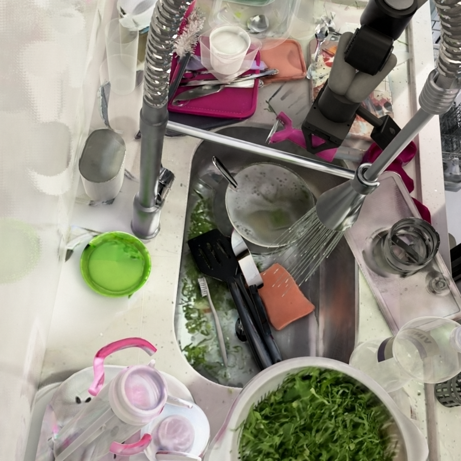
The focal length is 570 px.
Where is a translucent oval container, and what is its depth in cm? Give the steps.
Location: (100, 151)
Endpoints: (98, 200), (104, 127)
Size in the image = √((104 − 98)² + (200 − 127)²) = 73 px
Real size ≈ 11.5 cm
Depth = focal length × real size / size in the image = 570 × 11.5 / 73 = 89.8 cm
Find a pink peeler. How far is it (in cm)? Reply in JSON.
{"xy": [294, 136], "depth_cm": 95.5}
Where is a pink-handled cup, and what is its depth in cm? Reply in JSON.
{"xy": [97, 433], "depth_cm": 61.8}
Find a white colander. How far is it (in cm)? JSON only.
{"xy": [401, 439], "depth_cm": 71.4}
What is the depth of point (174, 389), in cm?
79.0
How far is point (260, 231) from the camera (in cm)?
106.8
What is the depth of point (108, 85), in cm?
84.0
